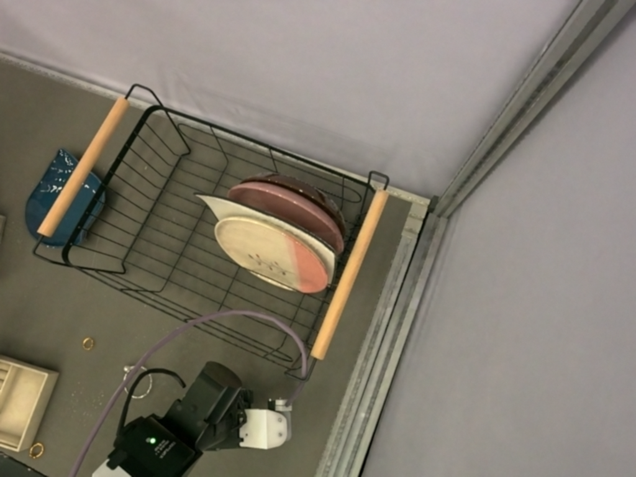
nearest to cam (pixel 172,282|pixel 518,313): pixel 518,313
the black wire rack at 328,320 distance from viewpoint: 0.521 metres
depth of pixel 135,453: 0.408 metres
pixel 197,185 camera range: 0.801 metres
